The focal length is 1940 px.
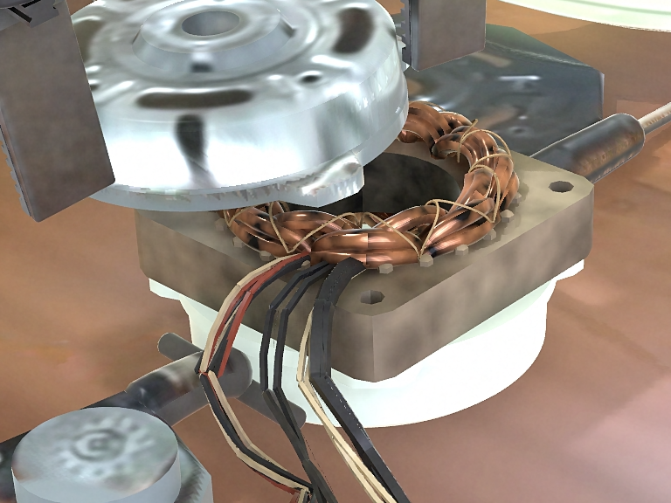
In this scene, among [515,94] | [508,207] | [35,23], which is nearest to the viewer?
[35,23]

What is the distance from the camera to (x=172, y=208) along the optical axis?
498mm

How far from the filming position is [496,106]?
68.9cm

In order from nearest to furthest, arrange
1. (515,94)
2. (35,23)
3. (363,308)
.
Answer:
(35,23), (363,308), (515,94)

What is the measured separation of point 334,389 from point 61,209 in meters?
0.08

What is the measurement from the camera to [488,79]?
70.9 cm

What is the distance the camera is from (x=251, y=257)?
0.51 meters

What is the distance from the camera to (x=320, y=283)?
50.0 centimetres

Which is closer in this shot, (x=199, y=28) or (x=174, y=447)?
(x=174, y=447)

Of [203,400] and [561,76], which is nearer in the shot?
[203,400]

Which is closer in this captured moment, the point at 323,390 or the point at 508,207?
the point at 323,390

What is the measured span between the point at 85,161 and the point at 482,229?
0.350 feet

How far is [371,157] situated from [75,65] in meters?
0.09

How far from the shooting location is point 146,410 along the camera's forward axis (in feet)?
1.62

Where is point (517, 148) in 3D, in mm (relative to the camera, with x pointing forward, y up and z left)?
(660, 35, -62)

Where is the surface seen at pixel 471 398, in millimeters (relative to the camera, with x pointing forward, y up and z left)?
(525, -40, -37)

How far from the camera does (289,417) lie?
470mm

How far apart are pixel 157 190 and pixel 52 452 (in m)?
0.08

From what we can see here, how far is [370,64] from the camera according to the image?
50.9cm

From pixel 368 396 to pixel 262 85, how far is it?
8.8 centimetres

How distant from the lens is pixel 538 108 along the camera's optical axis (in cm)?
68.6

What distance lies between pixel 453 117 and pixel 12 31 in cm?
15.0

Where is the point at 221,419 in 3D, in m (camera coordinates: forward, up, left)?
(0.490, -0.043, 0.029)
